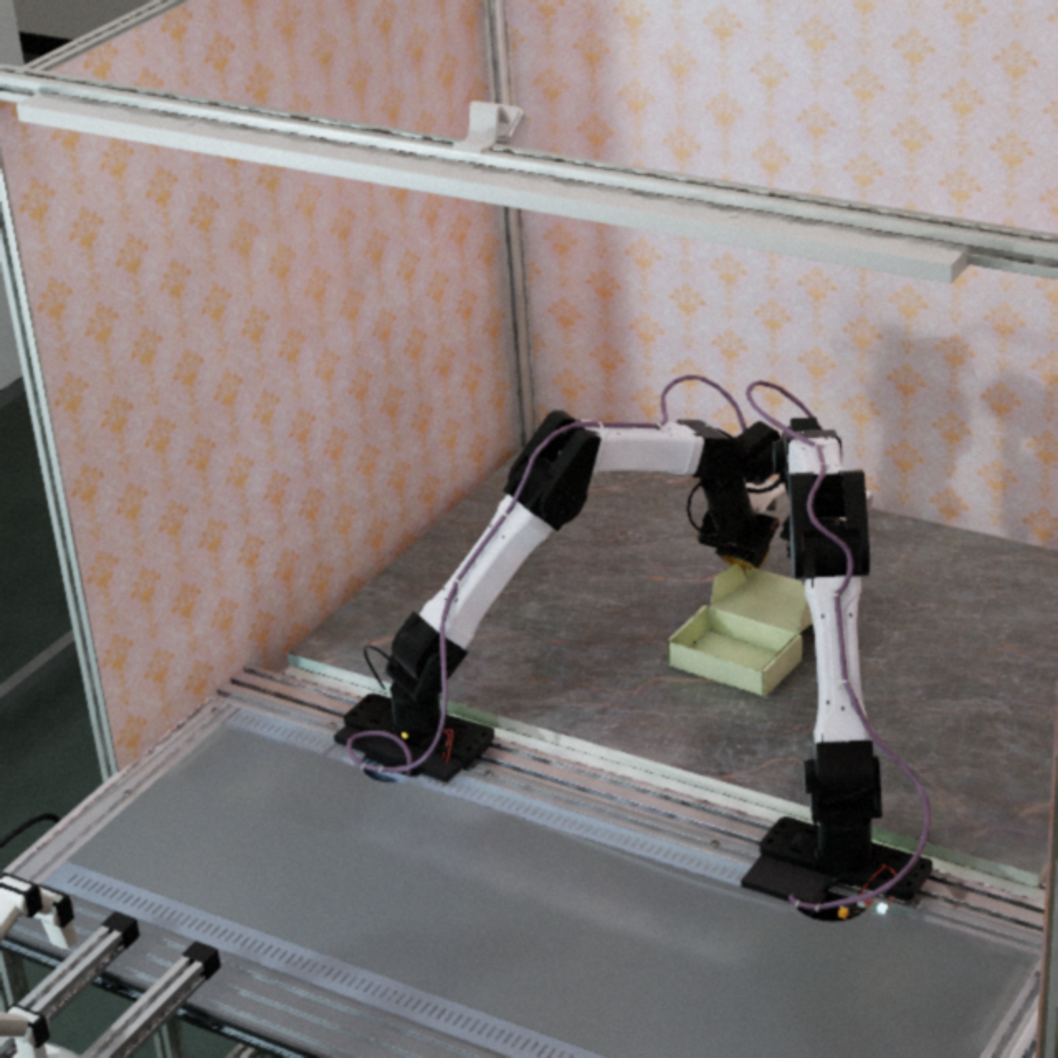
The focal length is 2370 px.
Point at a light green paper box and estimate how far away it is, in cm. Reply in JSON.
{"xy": [744, 594], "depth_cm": 330.6}
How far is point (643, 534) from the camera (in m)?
3.524
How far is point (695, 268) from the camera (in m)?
3.516
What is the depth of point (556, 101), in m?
3.501
